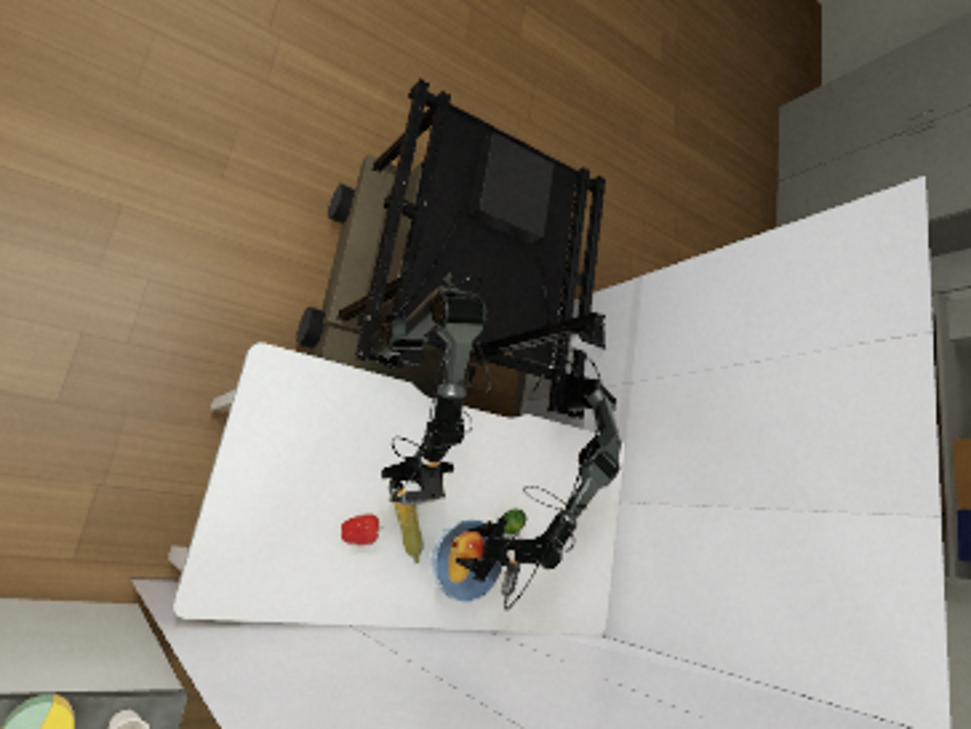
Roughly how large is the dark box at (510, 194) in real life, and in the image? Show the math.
Physical size ≈ 27.3 cm
Edge pixels: (504, 232), (519, 147)
Size in the image = √((519 − 504)² + (232 − 147)²) = 86 px
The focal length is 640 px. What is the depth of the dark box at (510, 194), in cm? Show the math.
Distance from the camera = focal length × physical size / size in the image = 640 × 27.3 / 86 = 203.2 cm
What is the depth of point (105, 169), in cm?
201.6
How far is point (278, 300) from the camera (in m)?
2.268
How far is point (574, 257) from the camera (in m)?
2.075
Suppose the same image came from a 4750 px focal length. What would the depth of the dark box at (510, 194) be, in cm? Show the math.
Distance from the camera = focal length × physical size / size in the image = 4750 × 27.3 / 86 = 1507.8 cm
